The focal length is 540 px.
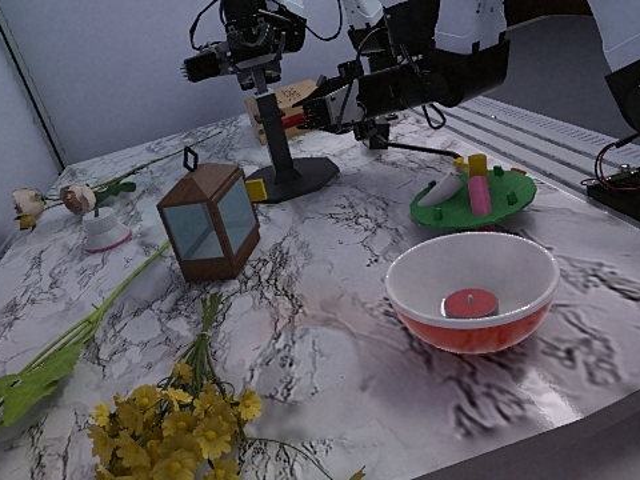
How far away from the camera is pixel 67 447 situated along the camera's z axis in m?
0.399

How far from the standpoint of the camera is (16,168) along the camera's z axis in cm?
105.3

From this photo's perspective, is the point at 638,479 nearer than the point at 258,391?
Yes

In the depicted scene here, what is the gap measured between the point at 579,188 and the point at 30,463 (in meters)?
0.584

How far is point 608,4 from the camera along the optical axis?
0.451m

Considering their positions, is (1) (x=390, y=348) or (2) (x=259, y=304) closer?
(1) (x=390, y=348)

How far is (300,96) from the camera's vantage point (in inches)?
40.72

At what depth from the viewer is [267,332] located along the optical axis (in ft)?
1.561

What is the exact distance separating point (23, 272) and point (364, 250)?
48.6cm

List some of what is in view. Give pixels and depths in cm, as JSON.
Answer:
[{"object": "pedestal", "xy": [300, 176], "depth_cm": 78.6}, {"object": "orange bowl", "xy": [503, 263], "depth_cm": 43.5}, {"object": "lantern", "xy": [194, 214], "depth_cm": 54.4}, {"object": "green disc", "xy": [478, 206], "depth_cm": 52.6}, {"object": "pale roses", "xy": [27, 199], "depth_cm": 84.0}, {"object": "yellow flowers", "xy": [135, 447], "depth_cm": 31.8}]

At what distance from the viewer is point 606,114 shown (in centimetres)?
76.6

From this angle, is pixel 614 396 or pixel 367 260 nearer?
pixel 614 396

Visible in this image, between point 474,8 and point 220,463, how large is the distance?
1.612 feet

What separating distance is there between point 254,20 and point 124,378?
0.560 metres

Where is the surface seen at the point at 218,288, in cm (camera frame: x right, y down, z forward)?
(-10.8, 5.2, 56.5)

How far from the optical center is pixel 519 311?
1.132 ft

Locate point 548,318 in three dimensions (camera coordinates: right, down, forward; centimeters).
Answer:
(17.0, 5.8, 41.7)

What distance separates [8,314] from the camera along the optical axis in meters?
0.621
